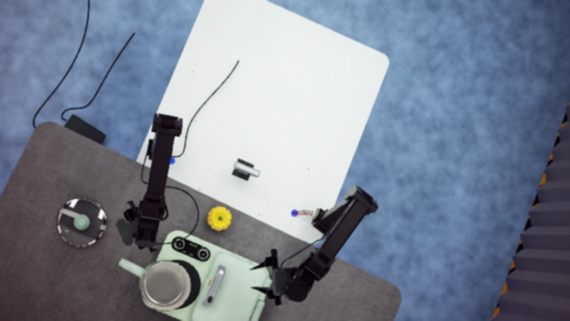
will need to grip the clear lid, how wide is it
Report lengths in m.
about 0.16 m
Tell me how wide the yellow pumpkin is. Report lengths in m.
about 0.08 m
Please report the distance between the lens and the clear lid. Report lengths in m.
about 3.04 m
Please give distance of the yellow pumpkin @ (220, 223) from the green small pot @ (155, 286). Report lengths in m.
about 0.30 m
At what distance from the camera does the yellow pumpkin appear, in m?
about 3.13 m
